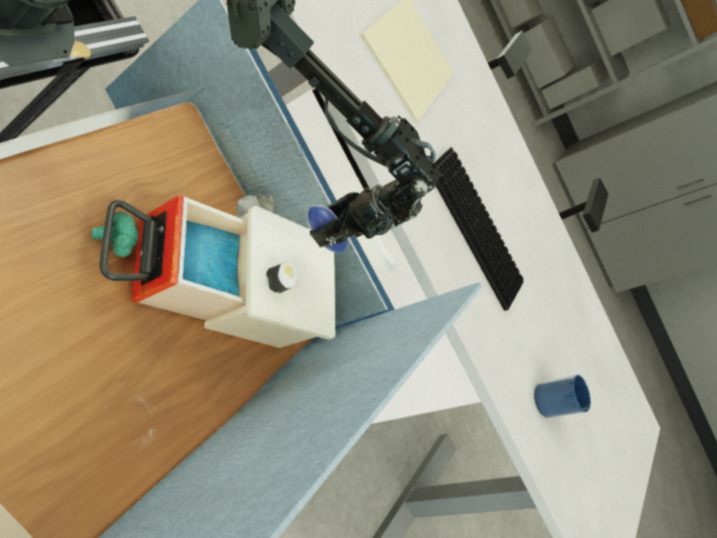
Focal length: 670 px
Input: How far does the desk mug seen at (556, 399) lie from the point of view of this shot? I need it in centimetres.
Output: 141.0
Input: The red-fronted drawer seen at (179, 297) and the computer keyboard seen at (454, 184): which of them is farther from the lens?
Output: computer keyboard
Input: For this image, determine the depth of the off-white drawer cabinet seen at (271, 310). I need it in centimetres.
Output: 84.9
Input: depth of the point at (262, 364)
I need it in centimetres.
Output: 95.0
